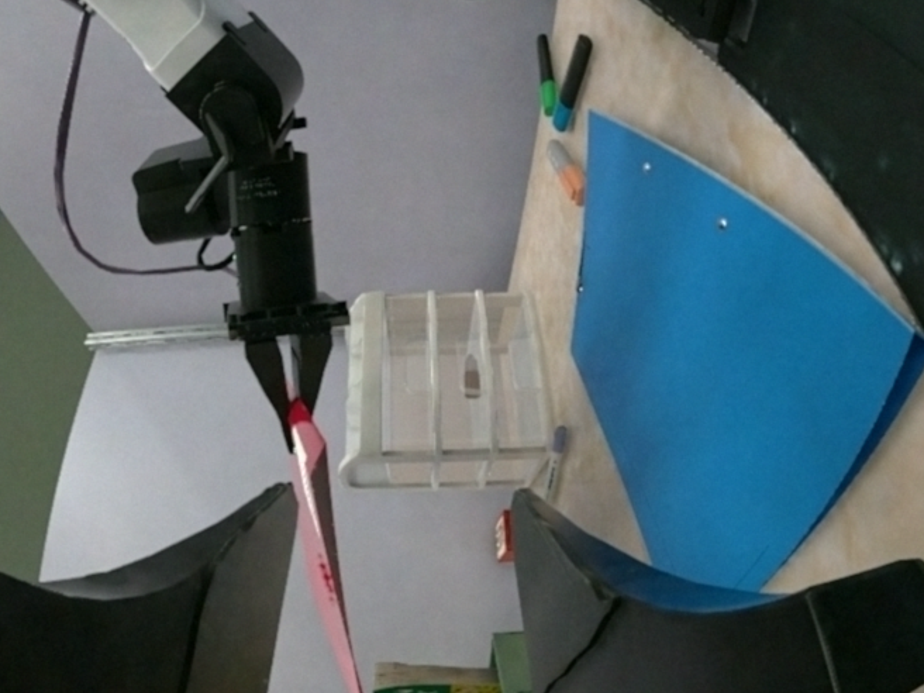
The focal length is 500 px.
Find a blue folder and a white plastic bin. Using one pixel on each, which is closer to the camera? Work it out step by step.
Blue folder: at (703, 317), depth ≈ 21.9 cm
White plastic bin: at (459, 369), depth ≈ 60.1 cm
Comparison: 21.9 < 60.1
Closer to the camera: blue folder
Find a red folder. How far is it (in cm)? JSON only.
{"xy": [307, 466], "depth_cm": 20.5}
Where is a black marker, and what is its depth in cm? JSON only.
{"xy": [583, 41], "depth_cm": 32.7}
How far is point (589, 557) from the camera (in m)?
0.090
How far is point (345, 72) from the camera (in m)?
0.549
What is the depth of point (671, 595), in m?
0.065
